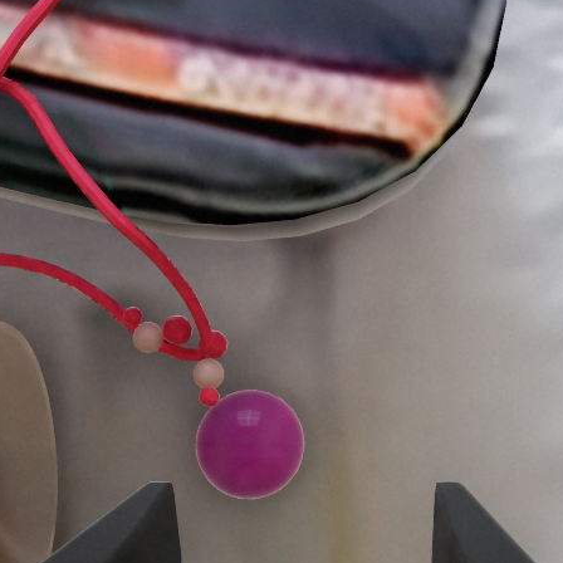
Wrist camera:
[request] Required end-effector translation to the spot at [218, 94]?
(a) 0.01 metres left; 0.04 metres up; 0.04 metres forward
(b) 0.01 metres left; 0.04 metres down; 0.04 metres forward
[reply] a
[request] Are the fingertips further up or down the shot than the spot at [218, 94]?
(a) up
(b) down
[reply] b
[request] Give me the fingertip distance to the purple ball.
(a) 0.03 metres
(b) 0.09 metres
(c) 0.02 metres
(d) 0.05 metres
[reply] d
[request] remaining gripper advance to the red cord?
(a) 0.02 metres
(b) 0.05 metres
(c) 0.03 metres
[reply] c
